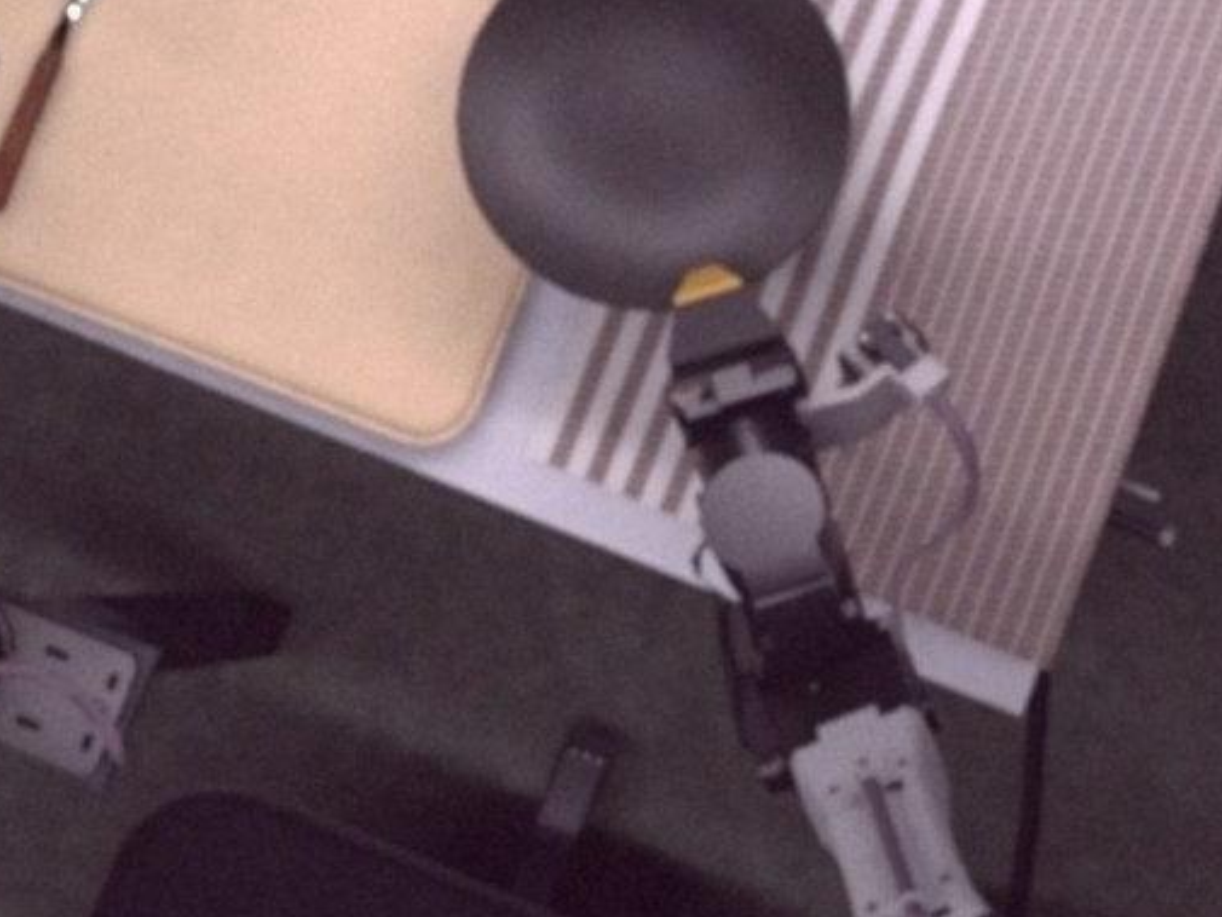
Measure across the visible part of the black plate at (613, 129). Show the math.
True size ≈ 20.9 cm
Edges: (454, 117), (851, 117)
Size in pixels = 851 − 454 = 397 px
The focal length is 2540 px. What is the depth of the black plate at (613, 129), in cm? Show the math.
Depth = focal length × true size / size in pixels = 2540 × 20.9 / 397 = 133.7 cm
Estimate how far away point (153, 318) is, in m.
1.442
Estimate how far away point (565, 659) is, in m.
2.092
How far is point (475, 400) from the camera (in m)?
1.407
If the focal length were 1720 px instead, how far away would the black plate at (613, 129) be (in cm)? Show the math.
Depth = focal length × true size / size in pixels = 1720 × 20.9 / 397 = 90.5 cm
